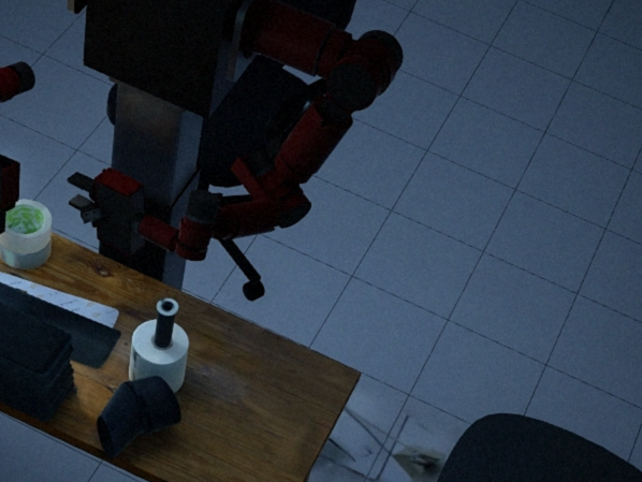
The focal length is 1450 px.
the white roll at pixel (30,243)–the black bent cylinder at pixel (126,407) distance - 0.4m.
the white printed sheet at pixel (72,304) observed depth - 2.8m.
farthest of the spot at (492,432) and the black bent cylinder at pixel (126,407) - The spot at (492,432).
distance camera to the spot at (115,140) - 3.0m.
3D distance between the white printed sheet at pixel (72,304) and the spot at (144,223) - 0.3m.
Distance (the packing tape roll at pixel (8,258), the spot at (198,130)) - 0.5m.
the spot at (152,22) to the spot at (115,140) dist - 0.4m.
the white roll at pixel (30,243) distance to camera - 2.8m.
